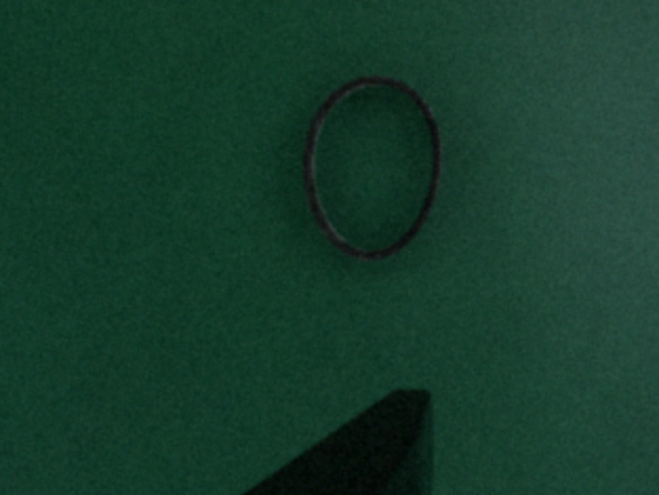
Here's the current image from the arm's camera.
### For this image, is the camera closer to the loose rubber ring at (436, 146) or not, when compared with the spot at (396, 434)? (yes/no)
no

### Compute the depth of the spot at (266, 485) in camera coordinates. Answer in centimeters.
around 8.0 centimeters

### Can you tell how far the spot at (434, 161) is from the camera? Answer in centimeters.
around 15.6 centimeters

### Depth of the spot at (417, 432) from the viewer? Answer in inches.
around 3.6 inches

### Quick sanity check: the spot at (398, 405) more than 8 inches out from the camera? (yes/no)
no

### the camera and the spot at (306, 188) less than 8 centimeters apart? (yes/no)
no

